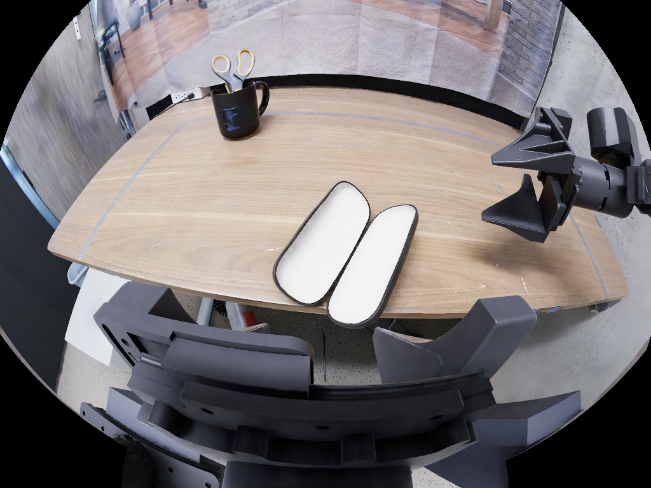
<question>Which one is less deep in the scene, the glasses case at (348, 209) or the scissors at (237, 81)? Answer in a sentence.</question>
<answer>It looks like the glasses case is nearer.</answer>
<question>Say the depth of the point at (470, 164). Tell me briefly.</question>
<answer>Close to 0.41 meters.</answer>
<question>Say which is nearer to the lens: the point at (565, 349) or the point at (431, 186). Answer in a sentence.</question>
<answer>Pretty sure it's the point at (431, 186).</answer>
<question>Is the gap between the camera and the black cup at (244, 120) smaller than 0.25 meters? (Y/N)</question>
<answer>N</answer>
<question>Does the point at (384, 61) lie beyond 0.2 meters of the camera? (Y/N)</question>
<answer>Y</answer>
